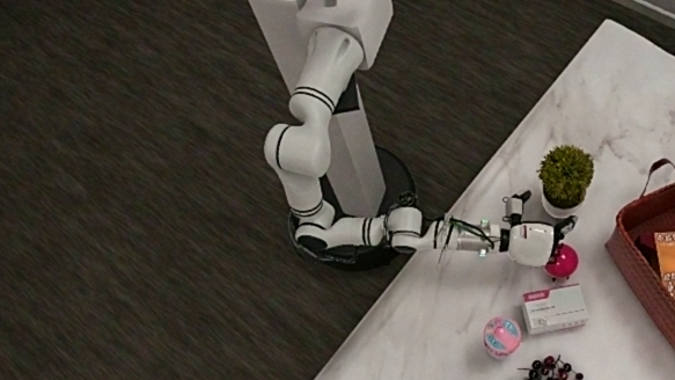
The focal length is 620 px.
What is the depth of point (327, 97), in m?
1.161
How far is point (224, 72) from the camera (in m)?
2.707
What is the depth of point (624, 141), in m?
1.516
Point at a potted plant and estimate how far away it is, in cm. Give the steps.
Location: (565, 201)
Opposite edges: (536, 170), (586, 188)
Apparent size = √((586 - 536)² + (188 - 170)²) = 53 px
Actual size ≈ 11.6 cm
Depth = focal length · actual size / apparent size = 620 · 11.6 / 53 = 135.7 cm
